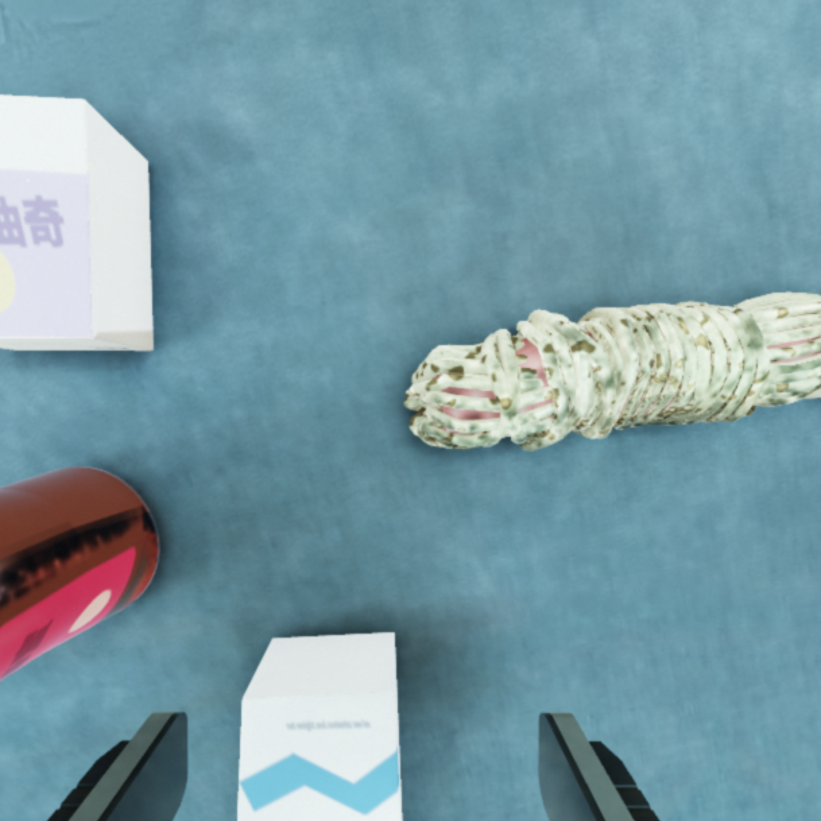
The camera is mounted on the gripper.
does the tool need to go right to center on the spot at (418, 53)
Yes

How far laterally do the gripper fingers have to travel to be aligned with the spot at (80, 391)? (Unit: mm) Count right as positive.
-135

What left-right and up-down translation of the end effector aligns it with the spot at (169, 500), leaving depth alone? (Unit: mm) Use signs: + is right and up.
-95, 38

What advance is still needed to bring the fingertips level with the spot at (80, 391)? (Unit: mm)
82

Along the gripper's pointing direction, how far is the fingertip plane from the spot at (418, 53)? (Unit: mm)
82

